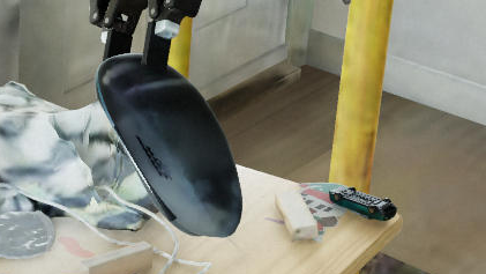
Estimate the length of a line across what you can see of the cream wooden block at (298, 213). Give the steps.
True span ≈ 2.8 cm
Edge pixels: (284, 221), (309, 208)
Apparent span = sqrt((309 - 284)^2 + (221 - 208)^2) = 28 px
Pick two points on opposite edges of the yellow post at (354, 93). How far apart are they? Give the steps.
True span ≈ 5.8 cm
Edge pixels: (339, 92), (380, 97)
Apparent span = sqrt((380 - 339)^2 + (97 - 92)^2) = 41 px
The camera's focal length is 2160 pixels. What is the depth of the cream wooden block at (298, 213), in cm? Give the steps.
Depth = focal length * true span / apparent span = 2160 * 2.8 / 28 = 216.0 cm
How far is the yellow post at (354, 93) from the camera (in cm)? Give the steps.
Depth = focal length * true span / apparent span = 2160 * 5.8 / 41 = 305.6 cm
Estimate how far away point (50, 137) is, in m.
2.09
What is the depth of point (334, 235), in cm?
211.1
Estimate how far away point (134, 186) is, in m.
2.11
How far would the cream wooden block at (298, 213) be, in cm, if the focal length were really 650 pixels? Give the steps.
Depth = focal length * true span / apparent span = 650 * 2.8 / 28 = 65.0 cm
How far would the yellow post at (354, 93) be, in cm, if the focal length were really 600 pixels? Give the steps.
Depth = focal length * true span / apparent span = 600 * 5.8 / 41 = 84.9 cm
